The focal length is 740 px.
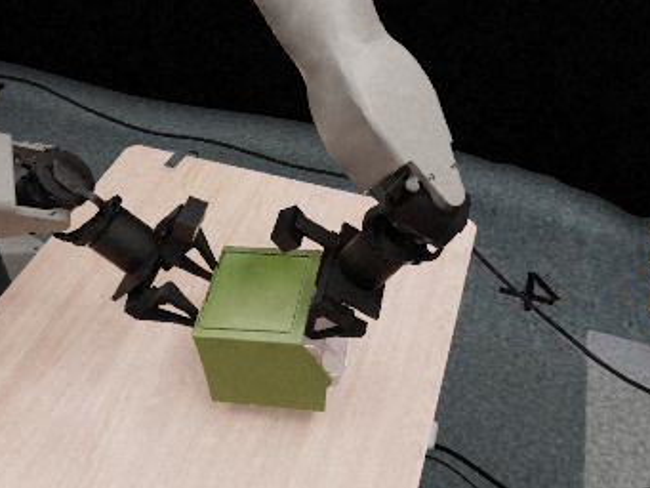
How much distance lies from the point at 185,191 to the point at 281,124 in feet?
3.931

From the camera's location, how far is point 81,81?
2.477m

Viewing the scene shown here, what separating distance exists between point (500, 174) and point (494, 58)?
14.47 inches

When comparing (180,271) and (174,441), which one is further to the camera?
(180,271)

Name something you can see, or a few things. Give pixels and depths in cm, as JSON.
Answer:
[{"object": "green storage box", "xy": [264, 313], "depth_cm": 82.7}]

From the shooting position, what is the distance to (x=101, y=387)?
0.939 metres

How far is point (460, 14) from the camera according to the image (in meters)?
2.045

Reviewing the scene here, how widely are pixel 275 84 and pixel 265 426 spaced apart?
1575mm

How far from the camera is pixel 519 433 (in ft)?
5.233

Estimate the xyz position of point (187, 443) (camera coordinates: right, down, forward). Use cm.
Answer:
(-15.9, 23.2, 88.8)

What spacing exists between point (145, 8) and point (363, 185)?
5.585ft

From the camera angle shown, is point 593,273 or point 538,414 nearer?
point 538,414

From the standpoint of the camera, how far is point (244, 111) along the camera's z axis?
2.385 m

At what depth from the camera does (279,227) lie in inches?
30.16

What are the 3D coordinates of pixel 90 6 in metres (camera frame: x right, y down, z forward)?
(-0.710, -0.723, 2.283)

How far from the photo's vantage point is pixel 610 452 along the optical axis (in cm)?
156.5

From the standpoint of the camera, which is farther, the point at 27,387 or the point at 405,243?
the point at 27,387

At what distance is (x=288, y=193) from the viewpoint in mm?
1201
